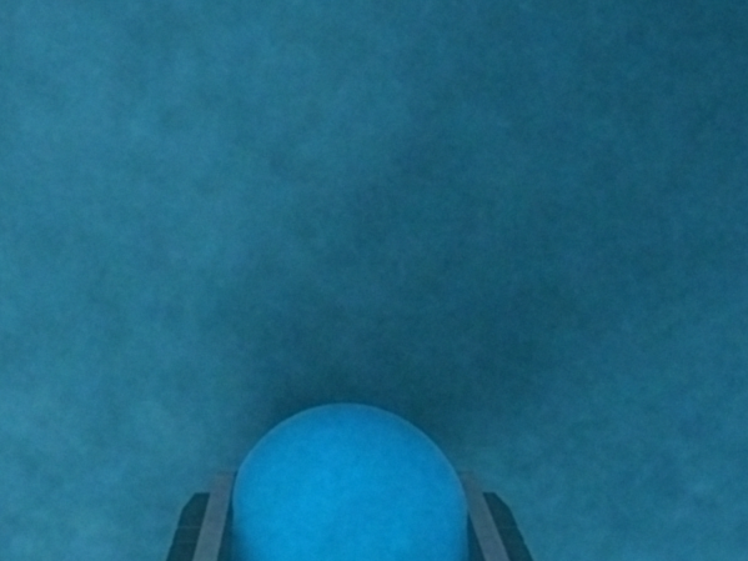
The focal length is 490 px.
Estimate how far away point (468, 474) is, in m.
0.125
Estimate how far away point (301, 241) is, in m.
0.127
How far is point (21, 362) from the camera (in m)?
0.142
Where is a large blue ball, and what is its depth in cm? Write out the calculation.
Pixel: (326, 527)
Edge pixels: (232, 541), (468, 541)
Size in the image = 468 - 232 = 236 px
Physical size ≈ 5.2 cm
Depth = focal length × physical size / size in the image = 490 × 5.2 / 236 = 10.8 cm
